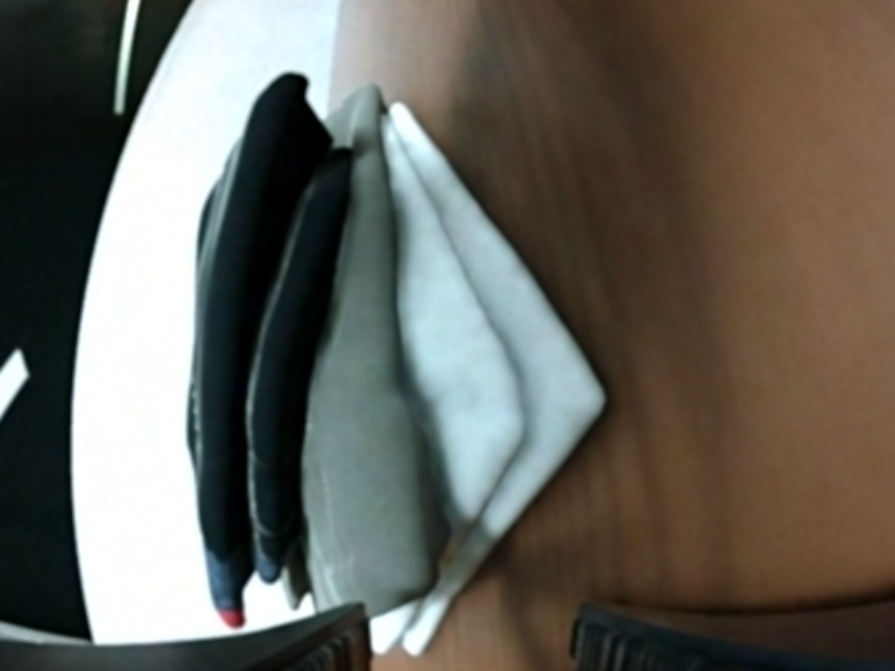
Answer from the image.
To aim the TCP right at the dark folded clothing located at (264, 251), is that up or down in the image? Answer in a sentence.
It's up.
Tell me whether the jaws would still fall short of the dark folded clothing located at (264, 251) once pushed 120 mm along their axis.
No.
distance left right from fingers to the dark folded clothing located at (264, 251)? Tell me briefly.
66 mm left, approximately.
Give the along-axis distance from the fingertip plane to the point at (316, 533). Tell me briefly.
About 62 mm, forward only.
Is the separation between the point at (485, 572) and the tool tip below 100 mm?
Yes.
